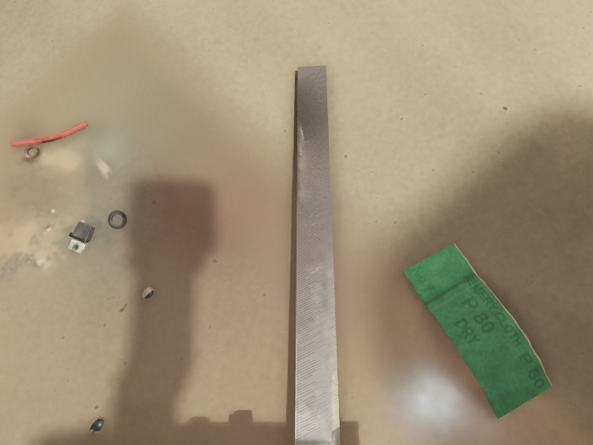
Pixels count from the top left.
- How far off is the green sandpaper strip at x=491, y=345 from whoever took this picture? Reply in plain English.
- 8.7 inches or so.
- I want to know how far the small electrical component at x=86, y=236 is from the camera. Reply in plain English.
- Depth: 9.8 inches.
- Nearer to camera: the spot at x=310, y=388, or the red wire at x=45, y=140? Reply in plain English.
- The spot at x=310, y=388 is nearer.
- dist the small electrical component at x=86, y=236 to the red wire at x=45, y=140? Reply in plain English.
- Close to 3.0 inches.
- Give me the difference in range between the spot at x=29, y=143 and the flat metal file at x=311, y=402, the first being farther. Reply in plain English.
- About 2.2 inches.
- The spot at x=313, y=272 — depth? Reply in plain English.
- 9.1 inches, roughly.
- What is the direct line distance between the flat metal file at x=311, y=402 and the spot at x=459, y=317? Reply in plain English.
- About 3.9 inches, straight-line.
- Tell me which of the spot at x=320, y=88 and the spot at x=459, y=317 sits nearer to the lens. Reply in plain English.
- Closer: the spot at x=459, y=317
